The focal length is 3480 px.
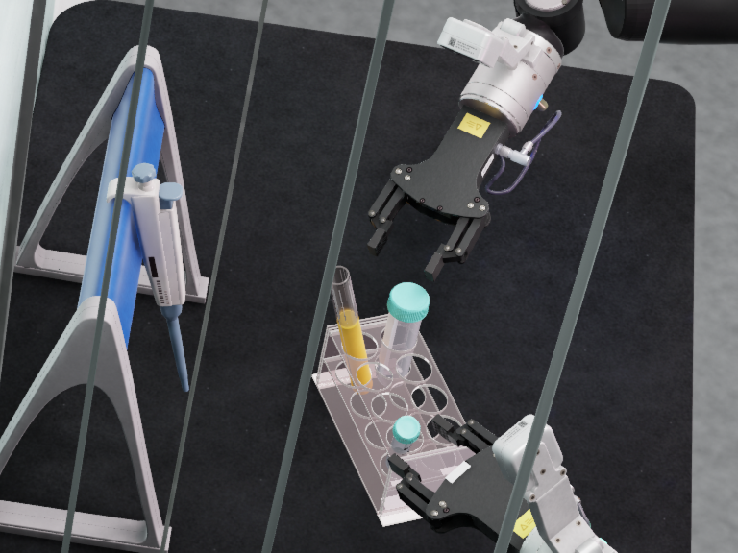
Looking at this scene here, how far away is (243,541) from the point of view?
111.25 inches

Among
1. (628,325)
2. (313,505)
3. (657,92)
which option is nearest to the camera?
(313,505)

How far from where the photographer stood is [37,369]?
2919 millimetres

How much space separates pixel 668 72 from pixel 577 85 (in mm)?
1234

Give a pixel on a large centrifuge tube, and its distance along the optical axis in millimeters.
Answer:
(407, 331), 2880 millimeters

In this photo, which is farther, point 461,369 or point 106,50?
point 106,50

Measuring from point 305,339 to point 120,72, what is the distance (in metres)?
0.315

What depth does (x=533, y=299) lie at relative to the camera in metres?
3.056

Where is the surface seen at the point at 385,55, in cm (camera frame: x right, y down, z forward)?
(1.6, -20.6, 323.9)

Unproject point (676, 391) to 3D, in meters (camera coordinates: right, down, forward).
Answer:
(0.266, 0.099, 3.006)

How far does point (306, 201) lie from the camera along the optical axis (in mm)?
3096

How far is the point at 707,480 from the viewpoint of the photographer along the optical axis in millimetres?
4006

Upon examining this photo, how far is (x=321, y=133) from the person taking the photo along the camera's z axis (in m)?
3.157

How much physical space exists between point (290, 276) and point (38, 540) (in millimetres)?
373

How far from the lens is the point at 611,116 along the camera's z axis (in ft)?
10.588

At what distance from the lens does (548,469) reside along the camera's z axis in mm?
2577

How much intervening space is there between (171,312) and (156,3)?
1.684m

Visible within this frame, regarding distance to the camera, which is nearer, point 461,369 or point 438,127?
point 461,369

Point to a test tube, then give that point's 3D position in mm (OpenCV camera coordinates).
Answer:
(350, 324), at (-15, 40, 2841)
